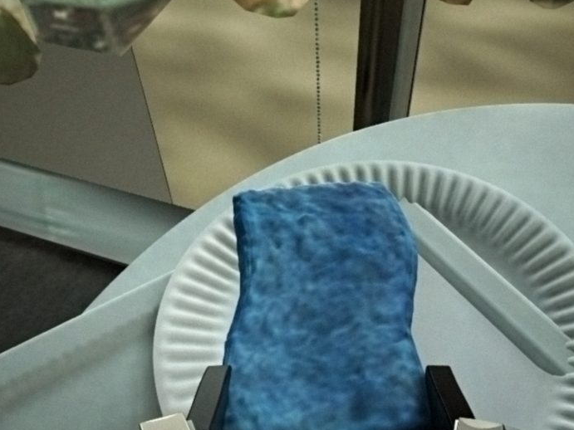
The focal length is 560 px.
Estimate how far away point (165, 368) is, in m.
0.25
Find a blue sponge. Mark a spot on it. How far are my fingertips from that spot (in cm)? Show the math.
Where the fingertips would meet: at (327, 387), depth ≈ 17.1 cm
Blue sponge: at (346, 292), depth ≈ 18.9 cm
Ahead = object depth - fingertip depth = 18.9 - 17.1 = 1.8 cm
Right of the fingertips ≈ 0.7 cm
Down from the fingertips ≈ -2.8 cm
Straight-line distance = √(ahead² + right² + down²) = √(1.8² + 0.7² + (-2.8)²) = 3.4 cm
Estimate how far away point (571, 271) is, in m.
0.29
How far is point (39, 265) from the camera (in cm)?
145.5
